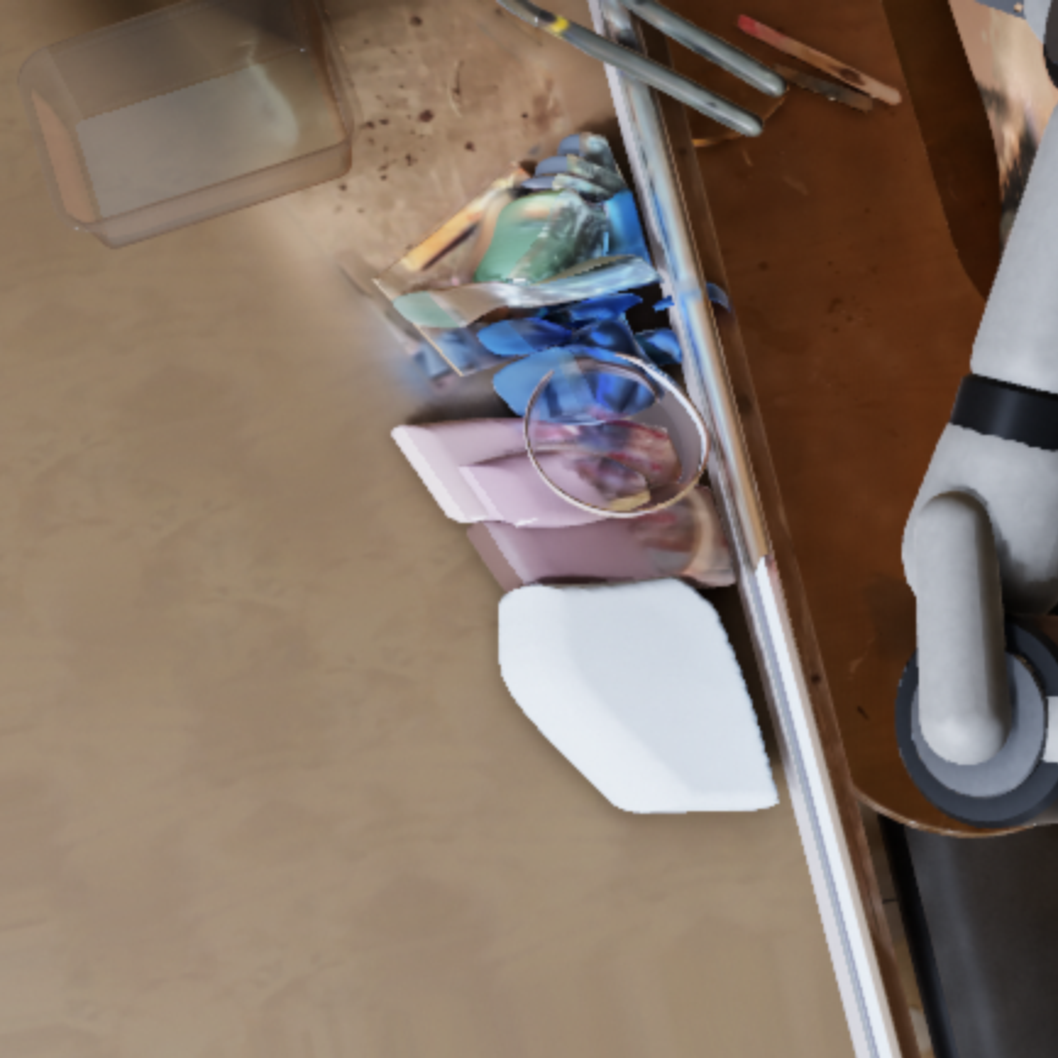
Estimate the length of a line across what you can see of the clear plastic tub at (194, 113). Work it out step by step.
Actual span ≈ 17.6 cm
Edge pixels: (39, 161), (346, 62)
Apparent span = √((346 - 39)² + (161 - 62)²) = 323 px
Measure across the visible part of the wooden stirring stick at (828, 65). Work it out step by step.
Actual span ≈ 11.6 cm
Edge pixels: (738, 21), (901, 101)
Apparent span = √((901 - 738)² + (101 - 21)²) = 182 px
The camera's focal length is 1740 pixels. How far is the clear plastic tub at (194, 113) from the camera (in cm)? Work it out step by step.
Depth = focal length × actual span / apparent span = 1740 × 17.6 / 323 = 94.8 cm
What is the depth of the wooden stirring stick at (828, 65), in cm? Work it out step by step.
Depth = focal length × actual span / apparent span = 1740 × 11.6 / 182 = 110.9 cm
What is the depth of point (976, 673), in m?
0.69
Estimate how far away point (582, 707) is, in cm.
88.6
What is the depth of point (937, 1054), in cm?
160.2
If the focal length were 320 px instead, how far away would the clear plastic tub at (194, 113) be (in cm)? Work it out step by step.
Depth = focal length × actual span / apparent span = 320 × 17.6 / 323 = 17.4 cm
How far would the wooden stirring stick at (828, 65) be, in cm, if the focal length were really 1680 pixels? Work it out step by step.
Depth = focal length × actual span / apparent span = 1680 × 11.6 / 182 = 107.1 cm
